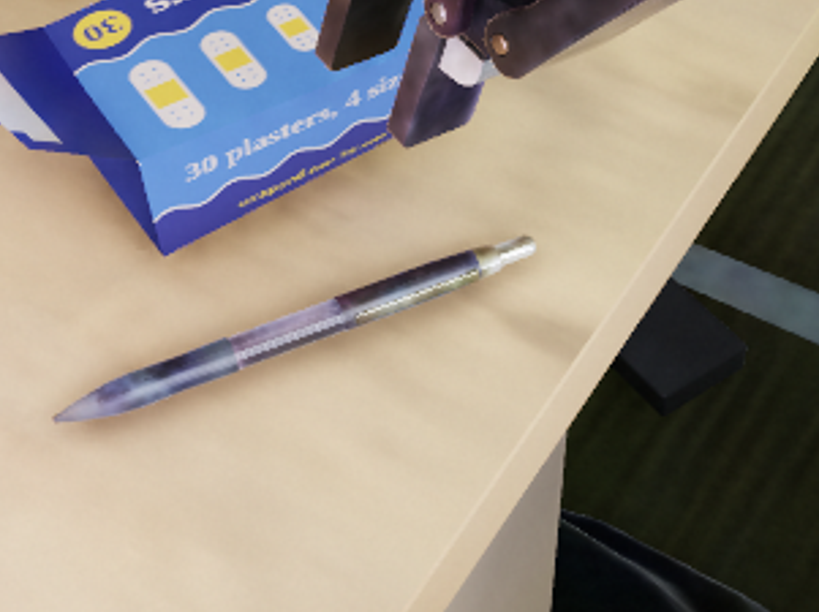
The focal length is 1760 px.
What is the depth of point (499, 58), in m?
0.37
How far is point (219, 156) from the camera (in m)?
0.48
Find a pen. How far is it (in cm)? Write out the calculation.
Location: (229, 360)
Opposite edges: (51, 421), (534, 242)
Apparent span = √((534 − 51)² + (421 − 242)²) = 515 px
Actual span ≈ 14.1 cm
Distance = focal length × actual span ÷ apparent span = 1760 × 14.1 ÷ 515 = 48.2 cm
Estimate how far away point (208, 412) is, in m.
0.46
